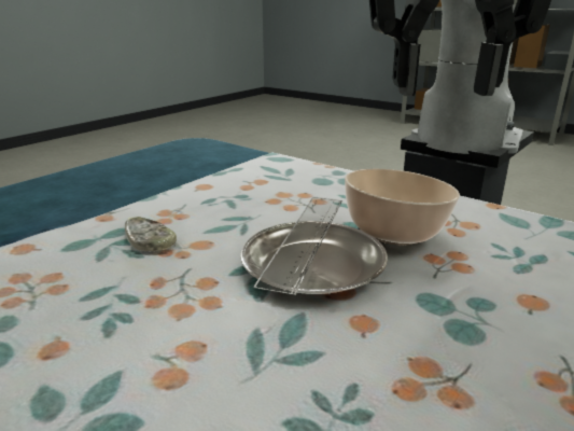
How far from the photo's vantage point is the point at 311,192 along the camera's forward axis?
0.647 m

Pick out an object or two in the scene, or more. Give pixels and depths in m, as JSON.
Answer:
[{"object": "clear plastic ruler", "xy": [323, 213], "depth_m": 0.534}, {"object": "beige bowl", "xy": [380, 210], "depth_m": 0.454}]

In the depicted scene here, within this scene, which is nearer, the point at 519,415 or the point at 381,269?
the point at 519,415

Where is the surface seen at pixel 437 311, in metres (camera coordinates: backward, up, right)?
(-0.394, -0.081, 0.127)

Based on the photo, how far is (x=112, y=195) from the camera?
640mm

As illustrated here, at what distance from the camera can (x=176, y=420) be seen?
11.47 inches

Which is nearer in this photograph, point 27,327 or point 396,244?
point 27,327

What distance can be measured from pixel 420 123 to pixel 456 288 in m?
0.488

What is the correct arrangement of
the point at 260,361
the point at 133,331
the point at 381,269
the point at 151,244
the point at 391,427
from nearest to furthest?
the point at 391,427 < the point at 260,361 < the point at 133,331 < the point at 381,269 < the point at 151,244

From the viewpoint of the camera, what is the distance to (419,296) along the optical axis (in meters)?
0.414

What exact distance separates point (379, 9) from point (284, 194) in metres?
0.342

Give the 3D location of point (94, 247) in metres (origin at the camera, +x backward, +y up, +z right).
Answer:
(-0.501, -0.034, -0.206)

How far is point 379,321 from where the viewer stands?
1.253ft

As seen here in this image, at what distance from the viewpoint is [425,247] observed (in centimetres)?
49.9

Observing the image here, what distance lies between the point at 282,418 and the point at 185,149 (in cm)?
63.2

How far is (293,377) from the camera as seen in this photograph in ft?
1.066

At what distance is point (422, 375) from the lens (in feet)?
1.071

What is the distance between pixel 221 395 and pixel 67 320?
0.524ft
